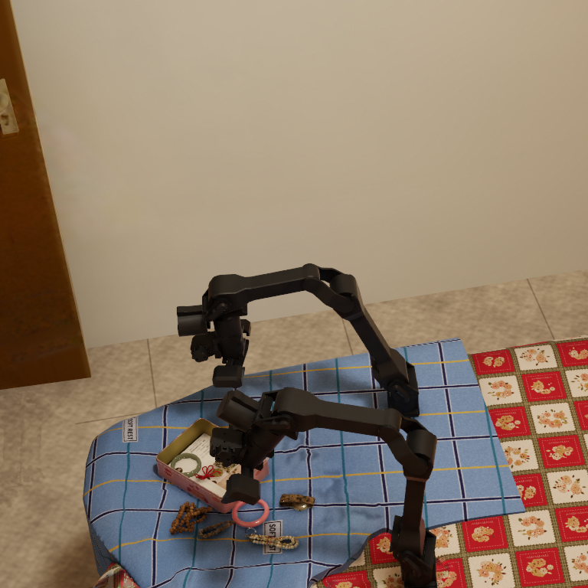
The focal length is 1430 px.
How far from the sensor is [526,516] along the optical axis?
295.8 cm

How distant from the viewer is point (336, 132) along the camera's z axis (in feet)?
13.19

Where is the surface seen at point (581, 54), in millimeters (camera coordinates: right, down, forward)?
(800, -665, 3985)

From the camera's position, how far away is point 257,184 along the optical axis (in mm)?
4090

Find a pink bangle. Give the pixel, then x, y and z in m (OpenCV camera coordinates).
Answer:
[239,507], at (-0.116, 0.451, 3.027)

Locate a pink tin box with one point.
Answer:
[171,450]

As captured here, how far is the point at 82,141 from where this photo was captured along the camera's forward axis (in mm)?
3901

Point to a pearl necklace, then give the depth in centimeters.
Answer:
(270, 539), 293.9 centimeters

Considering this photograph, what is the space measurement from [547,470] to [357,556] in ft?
1.50

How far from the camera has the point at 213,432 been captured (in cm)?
267.6

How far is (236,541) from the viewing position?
295.8 centimetres

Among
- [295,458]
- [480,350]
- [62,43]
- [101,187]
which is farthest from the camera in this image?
[480,350]

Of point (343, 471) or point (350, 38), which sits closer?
point (343, 471)

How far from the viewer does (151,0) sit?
3.66 m

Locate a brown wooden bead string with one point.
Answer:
(187, 517)

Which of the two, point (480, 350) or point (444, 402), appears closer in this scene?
point (444, 402)

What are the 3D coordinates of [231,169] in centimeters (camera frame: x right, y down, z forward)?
(-17.6, -35.1, 404.3)

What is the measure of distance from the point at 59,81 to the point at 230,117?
0.48 meters

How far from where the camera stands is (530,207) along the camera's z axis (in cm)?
431.2

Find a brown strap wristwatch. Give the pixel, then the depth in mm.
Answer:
(296,501), 3000 mm

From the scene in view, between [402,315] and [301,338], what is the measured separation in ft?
1.06

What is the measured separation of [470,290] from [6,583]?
1.68m
